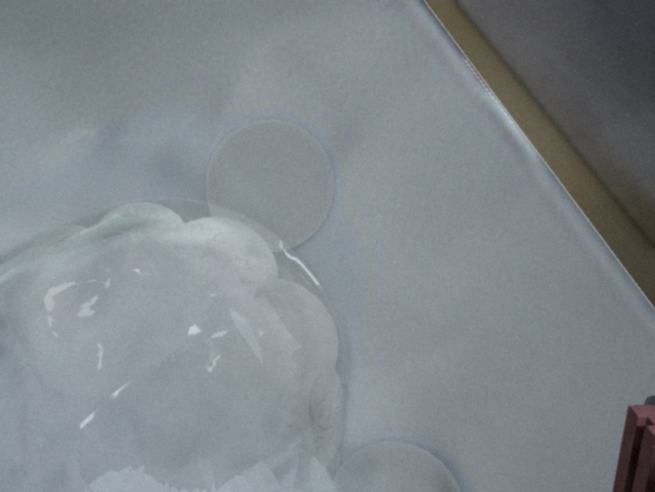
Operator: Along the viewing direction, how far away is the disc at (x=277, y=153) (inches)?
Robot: About 9 inches
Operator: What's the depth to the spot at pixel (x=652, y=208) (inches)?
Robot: About 30 inches
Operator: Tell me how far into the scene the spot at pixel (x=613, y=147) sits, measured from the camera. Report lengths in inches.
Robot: About 29 inches
